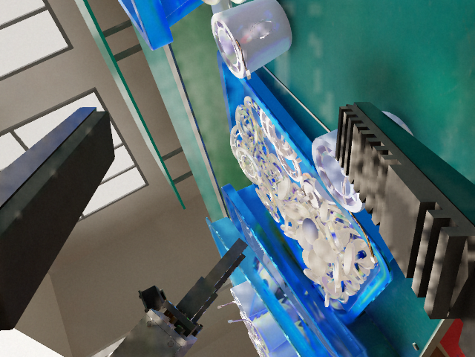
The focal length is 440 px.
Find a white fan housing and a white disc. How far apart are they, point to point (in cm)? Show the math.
White fan housing: at (241, 39), depth ~ 36.3 cm
White disc: at (307, 190), depth ~ 47.8 cm
Difference across the image ~ 14.7 cm
Depth difference = 47.8 - 36.3 = 11.5 cm
Distance = sqrt(difference across the image**2 + depth difference**2) = sqrt(14.7**2 + 11.5**2) = 18.7 cm
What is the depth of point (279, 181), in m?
0.594
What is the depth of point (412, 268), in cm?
6.0
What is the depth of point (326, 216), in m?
0.463
